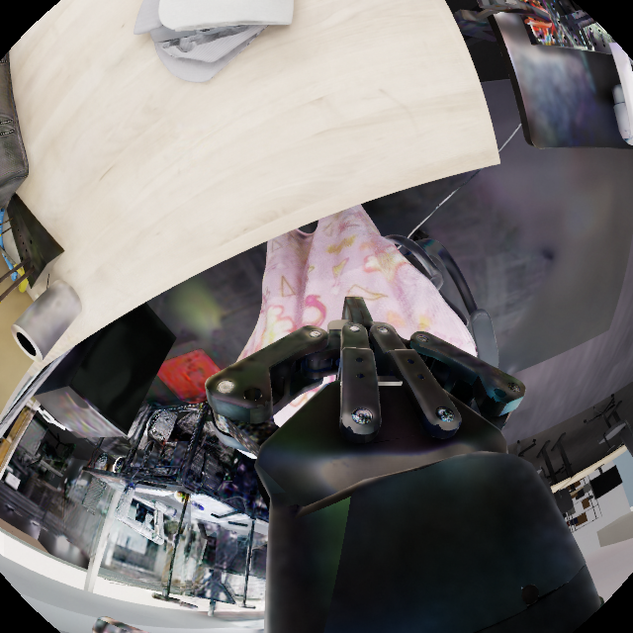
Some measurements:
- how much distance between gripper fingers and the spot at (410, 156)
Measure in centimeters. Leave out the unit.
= 26.1
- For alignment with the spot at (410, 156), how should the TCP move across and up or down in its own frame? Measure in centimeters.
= 10.6 right and 11.4 up
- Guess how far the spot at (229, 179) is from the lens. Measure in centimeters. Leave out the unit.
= 33.1
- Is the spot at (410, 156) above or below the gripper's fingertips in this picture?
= above
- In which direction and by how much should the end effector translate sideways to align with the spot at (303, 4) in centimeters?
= 3.2 left
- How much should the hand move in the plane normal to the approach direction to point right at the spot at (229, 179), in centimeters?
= 13.0 left and 8.3 up
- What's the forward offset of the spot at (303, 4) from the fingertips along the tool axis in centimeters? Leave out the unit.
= 18.4
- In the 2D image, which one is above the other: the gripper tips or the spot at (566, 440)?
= the gripper tips
